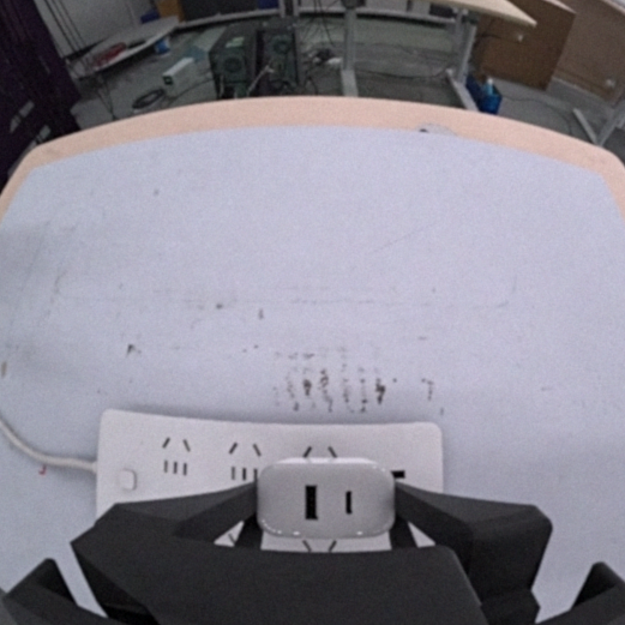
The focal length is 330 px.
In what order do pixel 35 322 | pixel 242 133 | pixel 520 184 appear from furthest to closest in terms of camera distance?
1. pixel 242 133
2. pixel 520 184
3. pixel 35 322

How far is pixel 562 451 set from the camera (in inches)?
7.07

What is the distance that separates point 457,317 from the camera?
22.5cm

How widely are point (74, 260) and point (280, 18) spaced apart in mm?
1683

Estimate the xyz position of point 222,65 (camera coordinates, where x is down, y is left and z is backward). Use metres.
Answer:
(-0.990, 0.373, -1.051)

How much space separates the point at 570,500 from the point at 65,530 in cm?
38.5

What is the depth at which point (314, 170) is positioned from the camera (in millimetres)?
286

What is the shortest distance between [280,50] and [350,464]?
1.631 m

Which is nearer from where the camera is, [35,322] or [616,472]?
[616,472]

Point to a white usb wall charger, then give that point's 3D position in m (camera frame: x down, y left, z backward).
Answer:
(286,484), at (0.059, 0.010, -0.104)

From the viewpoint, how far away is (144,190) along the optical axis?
29.1 cm

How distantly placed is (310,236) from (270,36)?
4.698ft

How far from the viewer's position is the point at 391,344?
0.720 ft

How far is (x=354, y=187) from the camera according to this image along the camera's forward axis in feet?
0.904

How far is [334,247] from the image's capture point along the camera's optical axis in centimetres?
25.1

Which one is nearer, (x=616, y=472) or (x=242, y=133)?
(x=616, y=472)

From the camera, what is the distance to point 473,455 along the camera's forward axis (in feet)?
0.613

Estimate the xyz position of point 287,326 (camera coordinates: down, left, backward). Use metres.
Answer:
(0.010, 0.017, -0.228)
